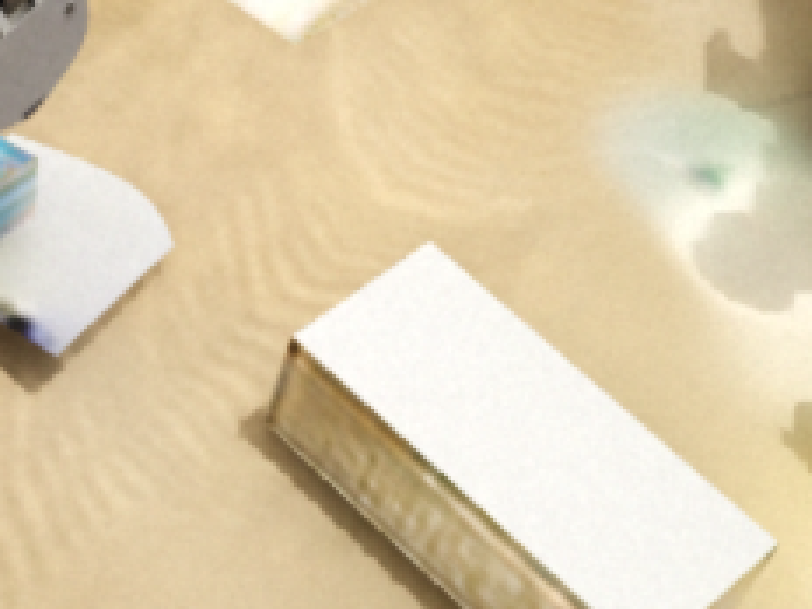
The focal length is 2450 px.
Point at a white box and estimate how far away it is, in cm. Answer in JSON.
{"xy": [519, 446], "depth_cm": 83.4}
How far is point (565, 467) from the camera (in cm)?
83.2
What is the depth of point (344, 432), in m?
0.852
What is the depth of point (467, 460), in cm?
82.6
